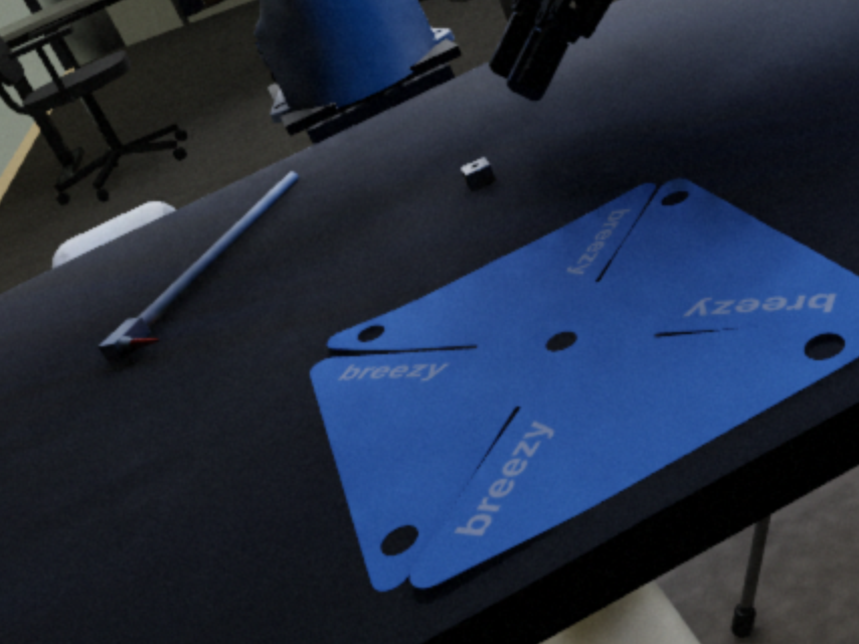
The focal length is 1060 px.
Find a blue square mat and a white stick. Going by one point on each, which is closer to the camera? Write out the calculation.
Blue square mat: pixel (741, 268), depth ≈ 43.9 cm
White stick: pixel (113, 349), depth ≈ 60.9 cm
Depths: 43.9 < 60.9
Closer: blue square mat
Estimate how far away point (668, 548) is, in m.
0.340
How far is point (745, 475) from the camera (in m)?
0.340
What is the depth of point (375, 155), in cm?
78.0
